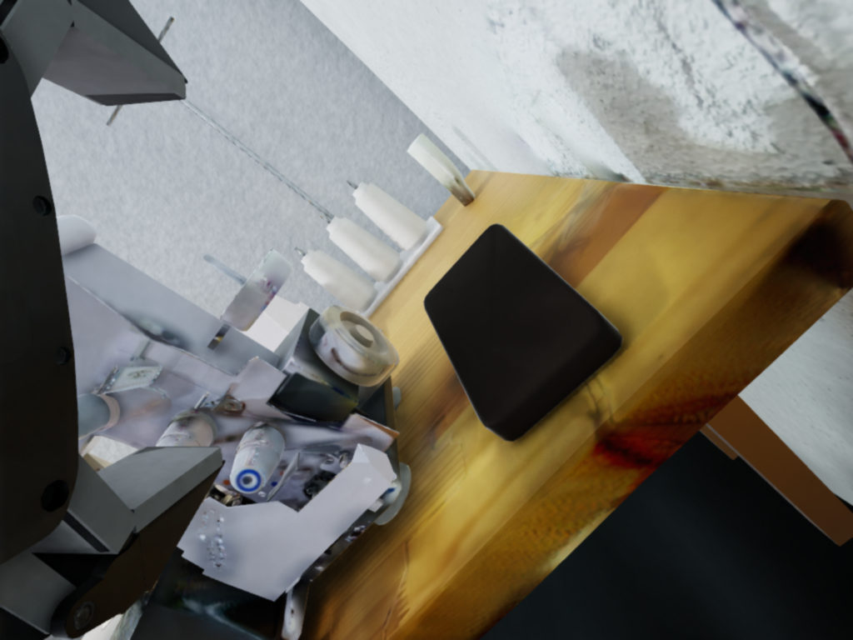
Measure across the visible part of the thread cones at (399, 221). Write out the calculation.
Actual size ≈ 11.5 cm
Endpoints: (360, 183), (422, 243)
Apparent size = sqrt((422 - 360)^2 + (243 - 183)^2) = 86 px
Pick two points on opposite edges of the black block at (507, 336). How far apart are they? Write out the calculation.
Actual size ≈ 8.1 cm
Endpoints: (462, 386), (562, 278)
Apparent size = sqrt((562 - 462)^2 + (386 - 278)^2) = 147 px
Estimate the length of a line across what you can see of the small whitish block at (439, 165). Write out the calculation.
Actual size ≈ 10.3 cm
Endpoints: (414, 141), (474, 199)
Apparent size = sqrt((474 - 414)^2 + (199 - 141)^2) = 83 px
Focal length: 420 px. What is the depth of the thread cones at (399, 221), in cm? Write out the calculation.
Depth = focal length * actual size / apparent size = 420 * 11.5 / 86 = 56.2 cm
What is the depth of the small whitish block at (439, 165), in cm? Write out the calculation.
Depth = focal length * actual size / apparent size = 420 * 10.3 / 83 = 52.1 cm
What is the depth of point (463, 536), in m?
0.211
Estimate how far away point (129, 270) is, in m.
0.230
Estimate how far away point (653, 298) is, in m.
0.205
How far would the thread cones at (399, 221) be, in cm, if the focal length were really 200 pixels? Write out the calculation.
Depth = focal length * actual size / apparent size = 200 * 11.5 / 86 = 26.7 cm
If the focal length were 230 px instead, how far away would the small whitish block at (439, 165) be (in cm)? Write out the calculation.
Depth = focal length * actual size / apparent size = 230 * 10.3 / 83 = 28.5 cm
